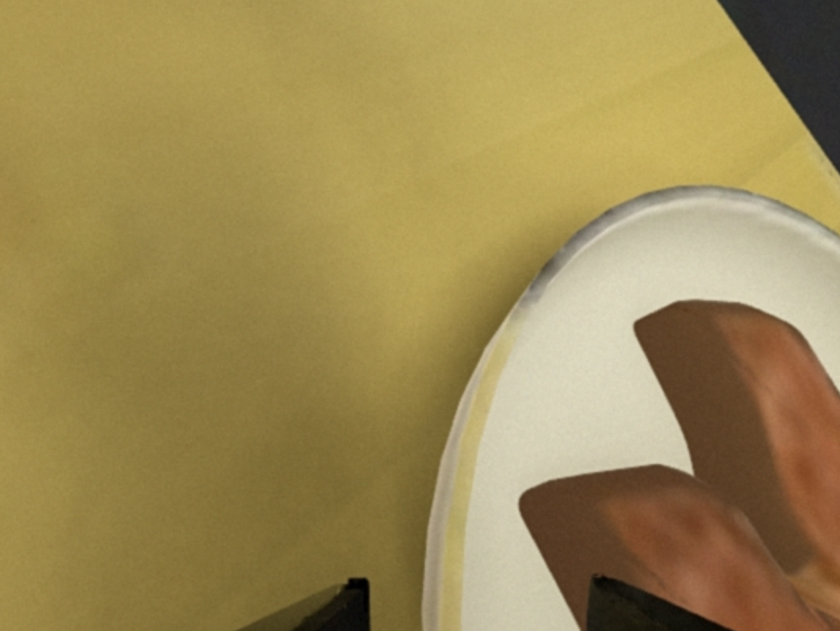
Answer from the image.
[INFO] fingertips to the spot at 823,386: 13 centimetres
